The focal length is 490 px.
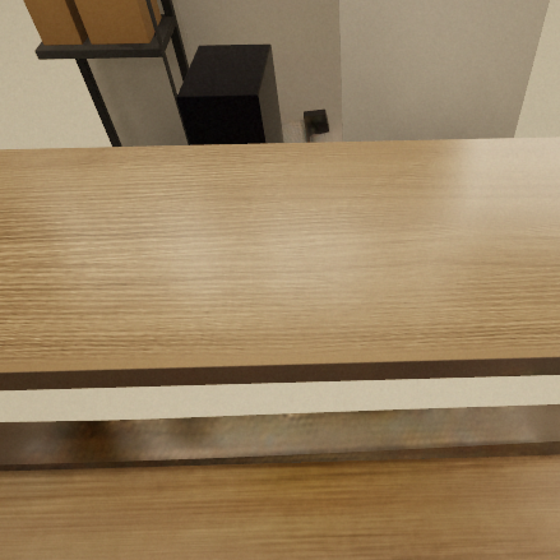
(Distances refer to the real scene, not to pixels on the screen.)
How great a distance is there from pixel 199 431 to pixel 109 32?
54.40 inches

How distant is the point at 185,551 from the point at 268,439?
0.097 meters

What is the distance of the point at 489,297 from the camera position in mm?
257

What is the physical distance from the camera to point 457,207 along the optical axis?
12.49 inches

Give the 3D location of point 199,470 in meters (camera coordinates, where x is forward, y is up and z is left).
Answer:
(0.346, -0.142, 0.057)

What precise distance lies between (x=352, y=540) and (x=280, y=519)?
0.052 metres

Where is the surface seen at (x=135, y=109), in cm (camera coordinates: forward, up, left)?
(191.9, 49.2, 43.4)

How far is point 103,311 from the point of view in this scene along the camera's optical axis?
0.284 metres

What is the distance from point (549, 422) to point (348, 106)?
1619 mm

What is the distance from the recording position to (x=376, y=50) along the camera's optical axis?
5.604 ft

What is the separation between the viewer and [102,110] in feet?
6.065

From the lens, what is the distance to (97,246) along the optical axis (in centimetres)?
32.6

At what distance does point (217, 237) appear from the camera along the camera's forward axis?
12.60 inches

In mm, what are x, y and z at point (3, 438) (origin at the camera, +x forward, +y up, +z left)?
(391, -128, 206)

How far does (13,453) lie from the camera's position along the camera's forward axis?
14.91 inches

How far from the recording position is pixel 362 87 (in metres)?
1.780
